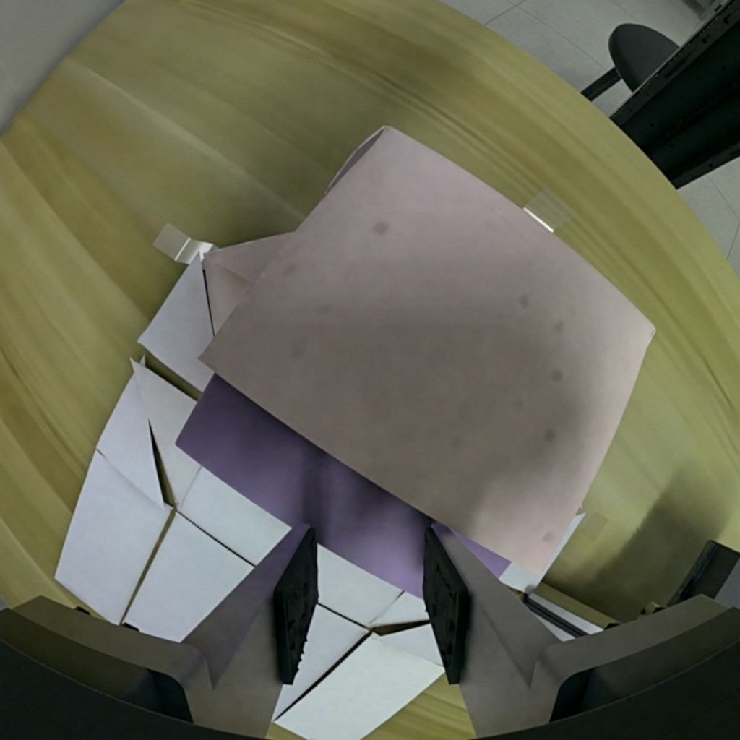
The lateral correction needed for the spot at pixel (0, 558) is to the left.
Along the gripper's pointing direction, the spot at pixel (241, 499) lies ahead of the fingertips by 3.0 in.
I need to move sideways to line up with the spot at pixel (241, 499), and the move is 2.6 in left.
The spot at pixel (175, 437) is positioned to the gripper's left.
Ignoring sideways offset, the spot at pixel (175, 437) is ahead of the fingertips along the gripper's pointing direction by 2.7 in.
The axial distance from the jaws to the spot at pixel (0, 558) is 3.6 in.
